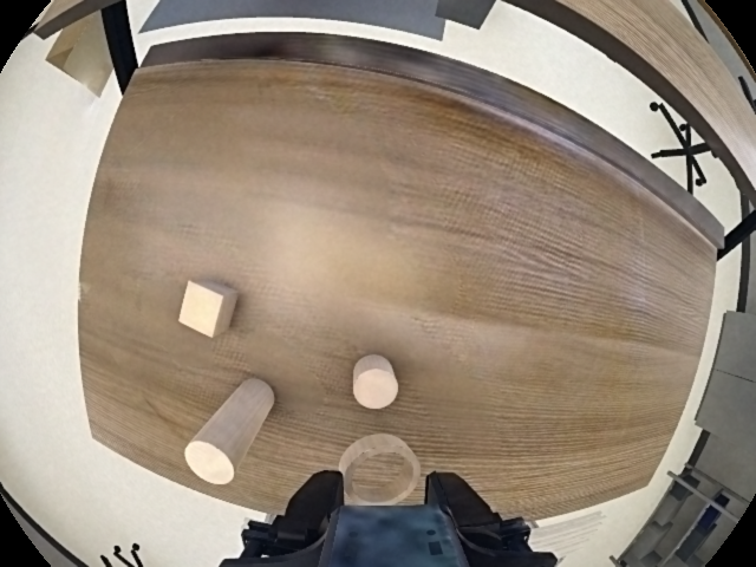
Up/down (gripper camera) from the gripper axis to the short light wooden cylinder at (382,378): up
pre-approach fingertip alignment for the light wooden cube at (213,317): left 111 millimeters, then up 81 millimeters
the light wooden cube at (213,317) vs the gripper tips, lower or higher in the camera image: higher
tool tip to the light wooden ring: 24 millimeters
